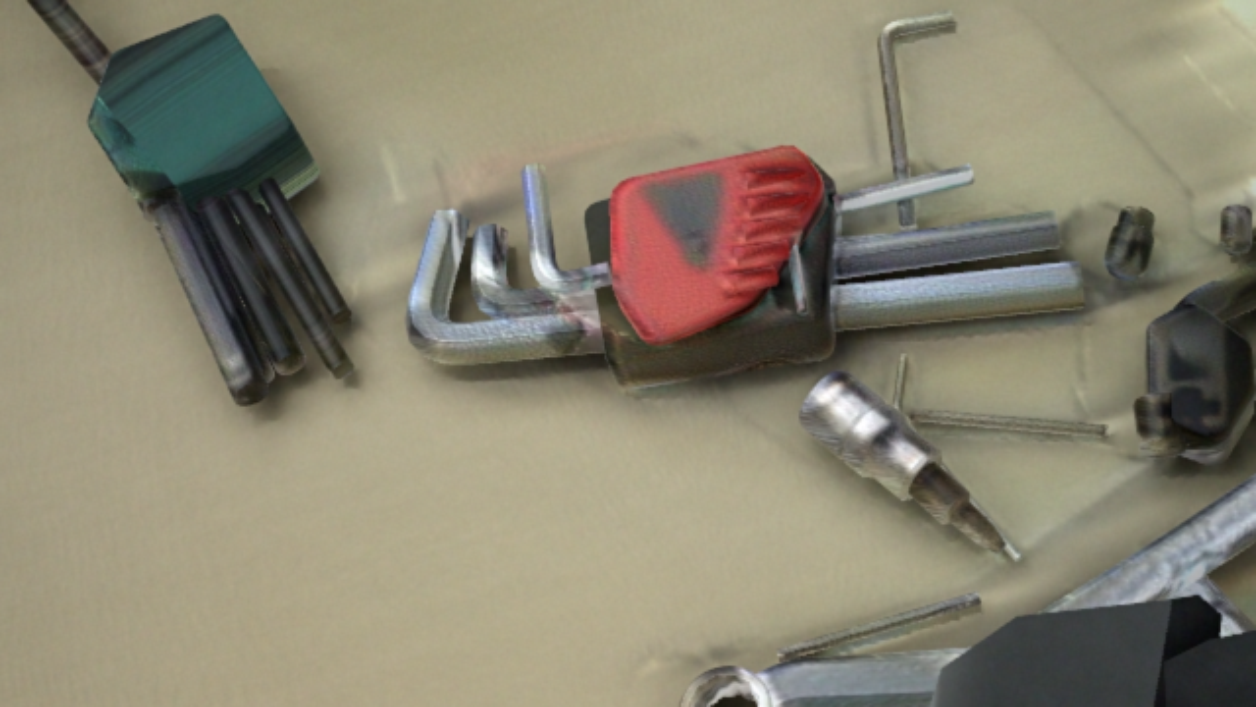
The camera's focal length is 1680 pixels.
1. How broad is the socket adapter?
0.014 m
2. Distance, the thin hex key near x=1054, y=427 to the long hex key near x=889, y=77?
0.120 m
3. Can you tell how far the long hex key near x=889, y=77 is from the camera?
0.469 m
4. So how far away from us is the socket adapter in this picture?
0.398 m
